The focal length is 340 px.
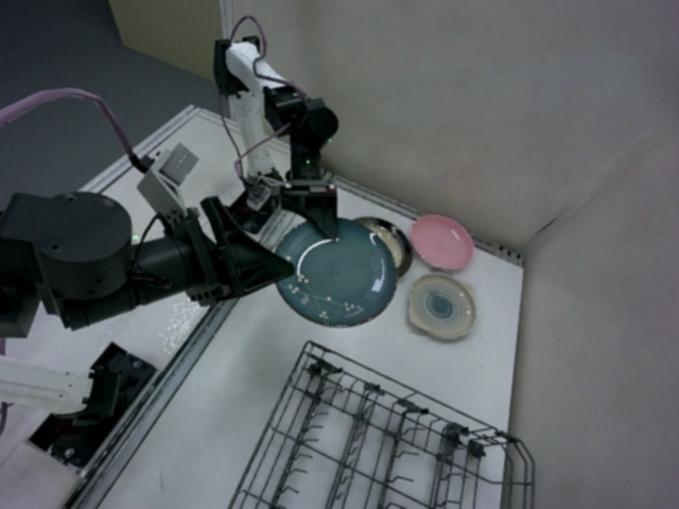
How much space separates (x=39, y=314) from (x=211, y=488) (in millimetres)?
533

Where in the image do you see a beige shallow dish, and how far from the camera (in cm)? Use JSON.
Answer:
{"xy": [447, 296], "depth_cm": 94.4}

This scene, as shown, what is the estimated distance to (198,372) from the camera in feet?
2.384

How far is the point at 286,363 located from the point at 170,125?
0.898 m

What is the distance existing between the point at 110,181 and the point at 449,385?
1.077m

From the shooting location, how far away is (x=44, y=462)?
23.07 inches

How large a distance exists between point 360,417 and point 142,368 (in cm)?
46.8

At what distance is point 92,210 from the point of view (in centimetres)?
21.9

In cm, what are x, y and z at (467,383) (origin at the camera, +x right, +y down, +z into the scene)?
(31.0, 31.4, 82.9)

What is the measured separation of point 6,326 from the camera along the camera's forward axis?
9.09 inches

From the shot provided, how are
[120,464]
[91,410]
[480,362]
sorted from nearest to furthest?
1. [91,410]
2. [120,464]
3. [480,362]

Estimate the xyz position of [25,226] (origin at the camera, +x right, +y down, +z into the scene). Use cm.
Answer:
(-18.9, -1.7, 19.5)

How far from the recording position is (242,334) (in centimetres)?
79.0

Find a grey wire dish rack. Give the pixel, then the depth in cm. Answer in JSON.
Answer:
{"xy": [476, 446], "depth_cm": 72.5}

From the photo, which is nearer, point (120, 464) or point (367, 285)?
point (367, 285)

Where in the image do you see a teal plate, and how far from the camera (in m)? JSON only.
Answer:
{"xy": [337, 287], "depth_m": 0.568}

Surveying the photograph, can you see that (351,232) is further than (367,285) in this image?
Yes

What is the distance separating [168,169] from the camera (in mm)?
304

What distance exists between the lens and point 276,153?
1.136 metres

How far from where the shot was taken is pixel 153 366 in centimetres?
69.8

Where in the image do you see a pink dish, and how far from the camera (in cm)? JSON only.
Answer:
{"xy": [447, 239], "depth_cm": 106.9}
